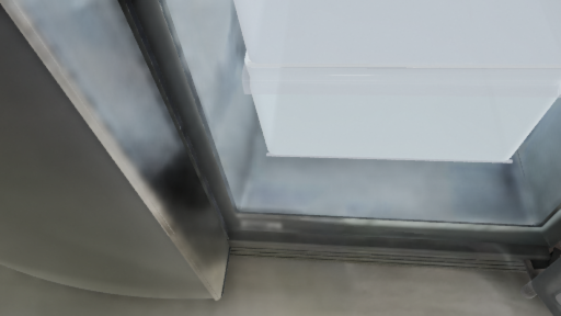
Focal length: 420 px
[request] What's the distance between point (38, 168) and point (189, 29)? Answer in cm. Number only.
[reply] 17.9
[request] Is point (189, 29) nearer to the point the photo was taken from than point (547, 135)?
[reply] yep
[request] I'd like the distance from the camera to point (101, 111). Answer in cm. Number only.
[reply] 30.4
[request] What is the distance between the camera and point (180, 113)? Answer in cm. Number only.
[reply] 46.4
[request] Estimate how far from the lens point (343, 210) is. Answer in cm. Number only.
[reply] 63.4
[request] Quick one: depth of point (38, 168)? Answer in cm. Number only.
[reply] 36.0
